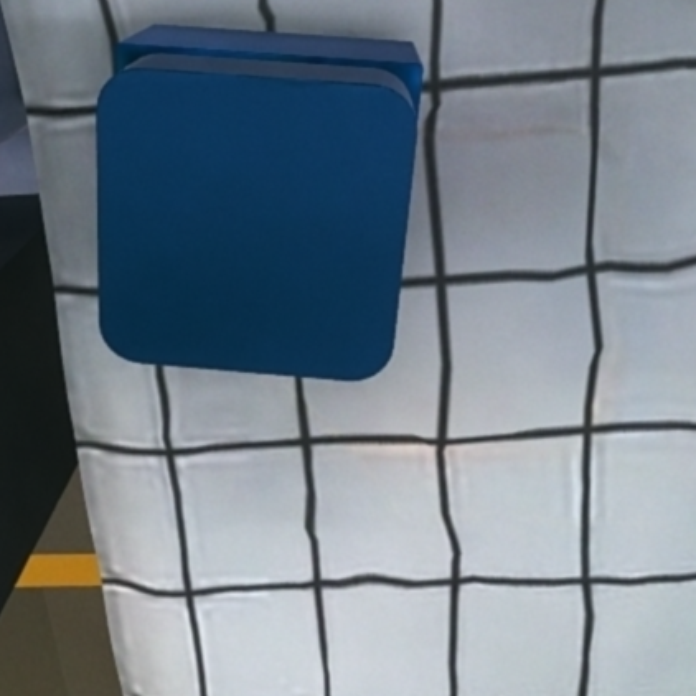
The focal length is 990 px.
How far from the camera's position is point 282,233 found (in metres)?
0.19

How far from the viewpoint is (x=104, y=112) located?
0.580ft

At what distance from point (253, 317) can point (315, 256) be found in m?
0.02

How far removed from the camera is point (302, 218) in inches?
7.26

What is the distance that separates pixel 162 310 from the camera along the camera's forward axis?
0.19 metres

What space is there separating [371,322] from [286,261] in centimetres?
2.1

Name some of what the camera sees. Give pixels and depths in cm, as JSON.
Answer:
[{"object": "small blue block", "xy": [300, 249], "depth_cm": 18.7}]

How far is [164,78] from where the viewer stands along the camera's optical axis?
6.86 inches

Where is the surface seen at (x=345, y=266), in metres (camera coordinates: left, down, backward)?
(0.001, -0.016, -0.188)

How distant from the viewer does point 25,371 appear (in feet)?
1.59

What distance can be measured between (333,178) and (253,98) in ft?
0.07

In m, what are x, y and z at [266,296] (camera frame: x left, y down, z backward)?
(0.016, -0.010, -0.191)

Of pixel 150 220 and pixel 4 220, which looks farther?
pixel 4 220

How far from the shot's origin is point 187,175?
7.14 inches

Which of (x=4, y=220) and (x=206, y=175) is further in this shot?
(x=4, y=220)

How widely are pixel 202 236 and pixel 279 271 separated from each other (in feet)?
0.05

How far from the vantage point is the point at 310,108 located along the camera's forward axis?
0.578ft
